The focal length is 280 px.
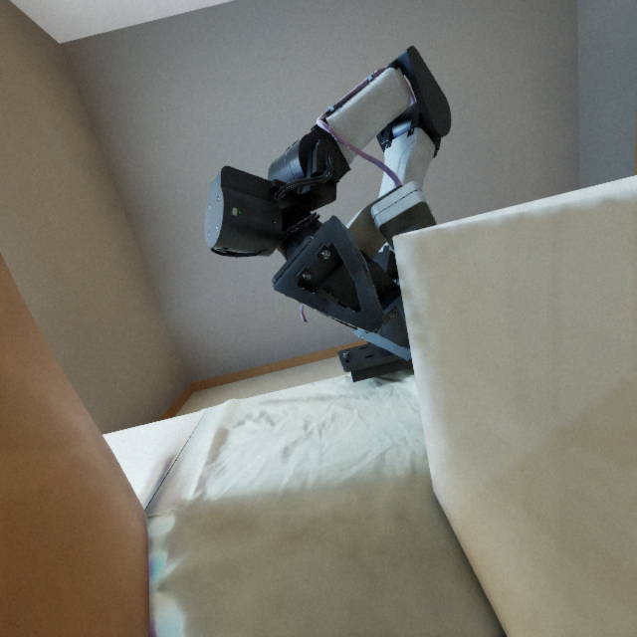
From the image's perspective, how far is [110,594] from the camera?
15.8cm

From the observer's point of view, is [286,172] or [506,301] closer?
[506,301]

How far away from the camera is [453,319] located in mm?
122

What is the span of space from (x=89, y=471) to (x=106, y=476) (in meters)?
0.032

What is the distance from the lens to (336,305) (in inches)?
7.26

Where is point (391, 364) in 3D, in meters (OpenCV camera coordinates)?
(0.111, 0.070, 0.417)

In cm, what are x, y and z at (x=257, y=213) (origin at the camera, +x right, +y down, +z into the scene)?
(-5.7, -9.7, 25.6)

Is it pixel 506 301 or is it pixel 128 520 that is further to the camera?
pixel 128 520

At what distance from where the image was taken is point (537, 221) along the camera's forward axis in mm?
65

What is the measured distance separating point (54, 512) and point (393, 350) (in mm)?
244

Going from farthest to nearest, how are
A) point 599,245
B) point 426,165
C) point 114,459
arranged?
point 426,165, point 114,459, point 599,245

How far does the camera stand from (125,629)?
159 millimetres

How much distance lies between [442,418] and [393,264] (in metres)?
0.248

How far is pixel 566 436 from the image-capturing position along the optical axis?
2.83 inches

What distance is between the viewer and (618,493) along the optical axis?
61mm

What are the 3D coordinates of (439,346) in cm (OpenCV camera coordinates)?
(6.4, 1.5, 14.5)

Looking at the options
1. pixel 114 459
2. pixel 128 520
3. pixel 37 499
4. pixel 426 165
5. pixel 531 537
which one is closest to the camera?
pixel 531 537

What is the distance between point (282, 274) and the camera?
0.693ft

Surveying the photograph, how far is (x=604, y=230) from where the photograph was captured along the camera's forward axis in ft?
0.167

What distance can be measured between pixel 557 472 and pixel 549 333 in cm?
4.2

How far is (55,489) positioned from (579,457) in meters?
0.228

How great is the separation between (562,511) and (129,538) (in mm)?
281

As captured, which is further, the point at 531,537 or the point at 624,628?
the point at 531,537
